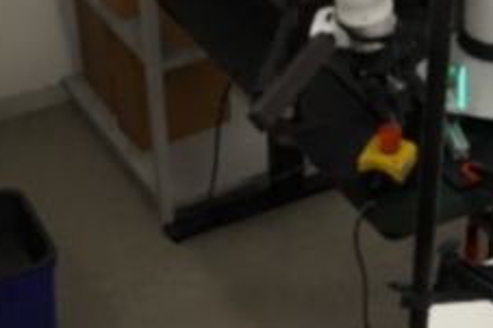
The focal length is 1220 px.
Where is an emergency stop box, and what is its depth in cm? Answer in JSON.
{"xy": [385, 166], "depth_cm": 198.9}
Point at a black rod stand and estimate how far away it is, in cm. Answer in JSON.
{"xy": [441, 9], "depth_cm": 139.6}
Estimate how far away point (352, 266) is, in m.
3.049
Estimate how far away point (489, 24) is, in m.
2.015
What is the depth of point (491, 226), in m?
2.027
